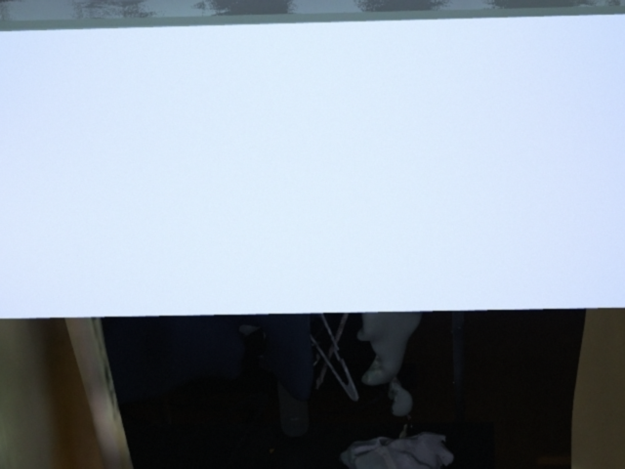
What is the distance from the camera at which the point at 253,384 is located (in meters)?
5.32

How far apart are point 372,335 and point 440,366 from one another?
1.03 m

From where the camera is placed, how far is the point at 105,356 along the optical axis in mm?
3570

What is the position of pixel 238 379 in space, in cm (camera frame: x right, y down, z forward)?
(-19.4, 38.3, 533.5)

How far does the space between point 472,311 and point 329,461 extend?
1128 millimetres

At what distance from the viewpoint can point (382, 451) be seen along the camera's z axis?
457.0 centimetres

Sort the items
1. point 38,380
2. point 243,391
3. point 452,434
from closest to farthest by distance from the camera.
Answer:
point 38,380 < point 452,434 < point 243,391

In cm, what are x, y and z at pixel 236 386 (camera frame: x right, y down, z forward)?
(-19.9, 39.9, 531.8)

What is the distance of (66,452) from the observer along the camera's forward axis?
3821mm

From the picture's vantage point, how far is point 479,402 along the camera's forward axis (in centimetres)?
538.5

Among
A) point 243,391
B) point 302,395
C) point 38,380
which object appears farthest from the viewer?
point 243,391

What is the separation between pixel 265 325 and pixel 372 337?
0.28m

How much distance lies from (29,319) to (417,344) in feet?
7.11

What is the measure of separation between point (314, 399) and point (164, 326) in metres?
1.04

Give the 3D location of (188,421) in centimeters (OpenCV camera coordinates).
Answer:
(-32.9, 49.9, 539.1)

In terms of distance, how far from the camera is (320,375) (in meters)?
4.72

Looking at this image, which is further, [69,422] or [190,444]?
[190,444]

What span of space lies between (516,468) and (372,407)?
43.3cm

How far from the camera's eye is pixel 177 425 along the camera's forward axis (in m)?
4.76

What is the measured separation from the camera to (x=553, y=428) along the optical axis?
529.8 cm

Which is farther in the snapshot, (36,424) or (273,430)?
(273,430)

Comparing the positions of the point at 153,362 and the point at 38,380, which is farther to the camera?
the point at 153,362

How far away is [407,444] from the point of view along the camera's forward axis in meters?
4.59
